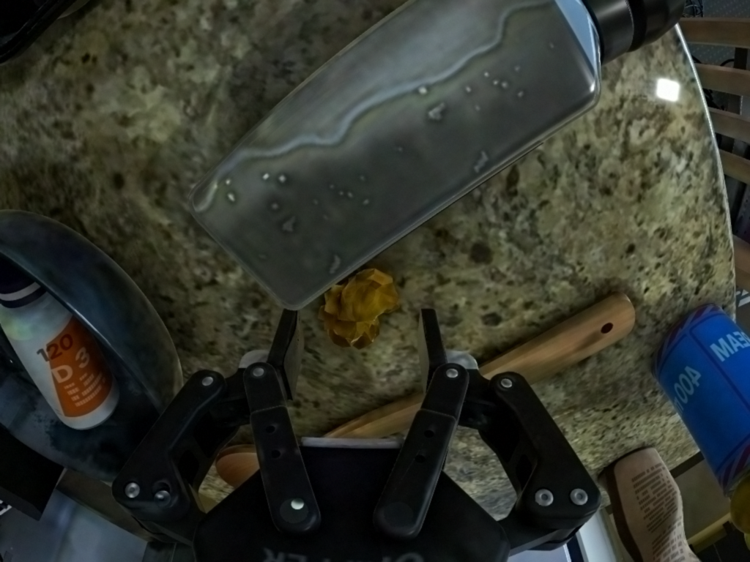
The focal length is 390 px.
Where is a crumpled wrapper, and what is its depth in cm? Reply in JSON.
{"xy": [363, 290], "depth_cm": 17.0}
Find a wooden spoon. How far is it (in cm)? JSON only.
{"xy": [606, 327], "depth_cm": 19.3}
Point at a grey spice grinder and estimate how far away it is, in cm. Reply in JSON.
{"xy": [344, 146], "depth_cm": 9.6}
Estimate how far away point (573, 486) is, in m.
0.086
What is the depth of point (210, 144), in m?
0.146
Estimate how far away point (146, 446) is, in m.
0.096
